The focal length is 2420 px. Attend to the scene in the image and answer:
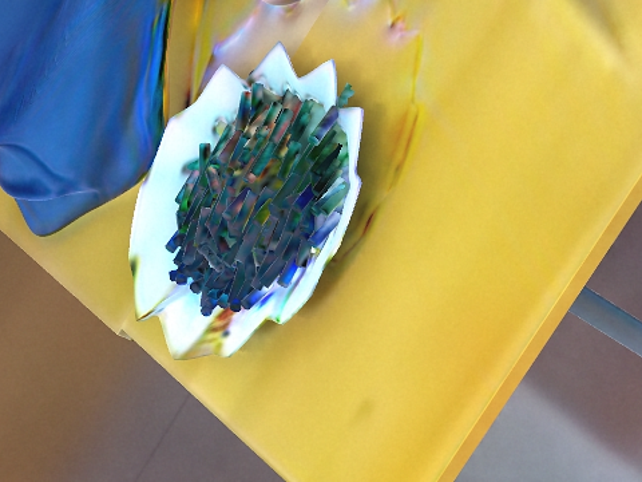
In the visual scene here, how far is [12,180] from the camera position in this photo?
1649mm

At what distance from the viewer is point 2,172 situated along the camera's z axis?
65.29 inches

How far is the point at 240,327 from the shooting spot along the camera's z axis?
1.534 m

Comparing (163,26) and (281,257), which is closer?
(281,257)

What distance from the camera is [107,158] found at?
163.5 centimetres

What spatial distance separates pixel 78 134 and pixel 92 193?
2.04 inches

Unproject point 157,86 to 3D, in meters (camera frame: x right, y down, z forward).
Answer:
(-0.112, -0.105, 1.649)

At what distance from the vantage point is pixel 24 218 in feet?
5.626

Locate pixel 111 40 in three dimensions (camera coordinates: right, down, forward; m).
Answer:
(-0.142, -0.136, 1.643)

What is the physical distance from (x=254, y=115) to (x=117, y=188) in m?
0.121

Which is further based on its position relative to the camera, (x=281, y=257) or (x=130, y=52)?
(x=130, y=52)

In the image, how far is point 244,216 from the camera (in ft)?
5.056

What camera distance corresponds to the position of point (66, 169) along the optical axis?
64.03 inches

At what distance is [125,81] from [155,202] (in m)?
0.089

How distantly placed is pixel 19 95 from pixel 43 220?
12.0cm

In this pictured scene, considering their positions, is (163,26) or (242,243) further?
(163,26)

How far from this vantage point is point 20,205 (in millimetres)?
1719

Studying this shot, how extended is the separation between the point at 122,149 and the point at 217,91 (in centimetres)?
7.8

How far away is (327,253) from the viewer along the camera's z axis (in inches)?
59.10

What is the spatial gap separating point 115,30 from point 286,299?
250mm

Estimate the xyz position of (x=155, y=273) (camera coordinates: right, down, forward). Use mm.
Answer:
(-109, 22, 1597)
